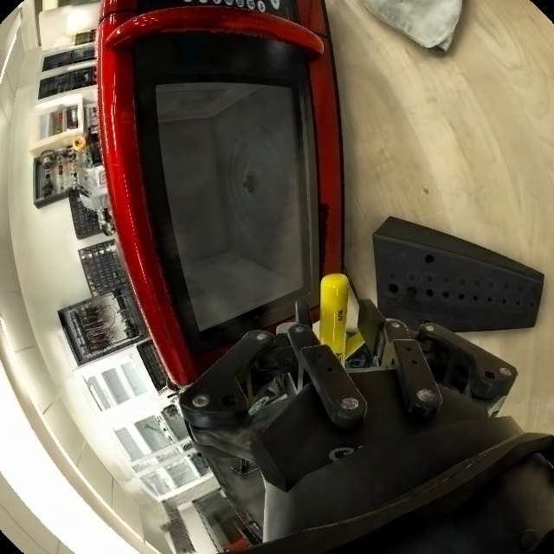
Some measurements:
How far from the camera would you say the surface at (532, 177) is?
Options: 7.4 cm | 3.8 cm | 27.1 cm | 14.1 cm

14.1 cm

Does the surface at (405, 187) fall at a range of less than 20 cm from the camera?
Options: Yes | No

No

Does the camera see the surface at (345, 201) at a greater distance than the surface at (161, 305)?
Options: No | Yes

Yes

